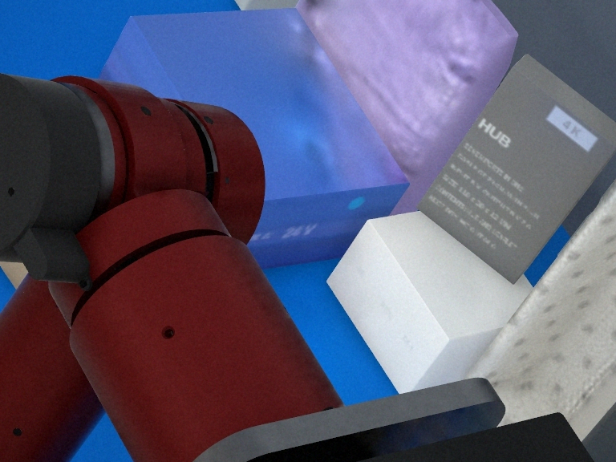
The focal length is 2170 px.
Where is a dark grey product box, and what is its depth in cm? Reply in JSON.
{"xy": [549, 159], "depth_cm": 193.0}
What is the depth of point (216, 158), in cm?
119.7
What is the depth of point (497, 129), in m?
1.940
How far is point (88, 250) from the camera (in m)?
1.113
